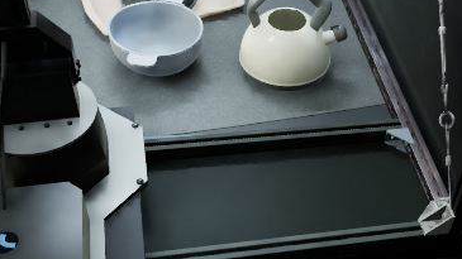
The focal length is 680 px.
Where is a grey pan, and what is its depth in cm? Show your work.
Pixel: (147, 29)
Edge pixels: (115, 53), (201, 20)
Size in the image = √((201 − 115)² + (53 − 20)²) = 92 px
Real size ≈ 12.5 cm
Depth = focal length × real size / size in the image = 680 × 12.5 / 92 = 92.4 cm
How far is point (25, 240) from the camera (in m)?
0.618
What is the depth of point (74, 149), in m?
0.672
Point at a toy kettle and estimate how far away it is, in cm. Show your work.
Pixel: (286, 42)
Edge pixels: (248, 29), (331, 43)
Size in the image = √((331 − 248)² + (43 − 29)²) = 84 px
Real size ≈ 11.2 cm
Depth = focal length × real size / size in the image = 680 × 11.2 / 84 = 90.7 cm
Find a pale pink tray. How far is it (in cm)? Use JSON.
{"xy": [209, 3], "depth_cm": 102.6}
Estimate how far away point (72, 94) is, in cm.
66.4
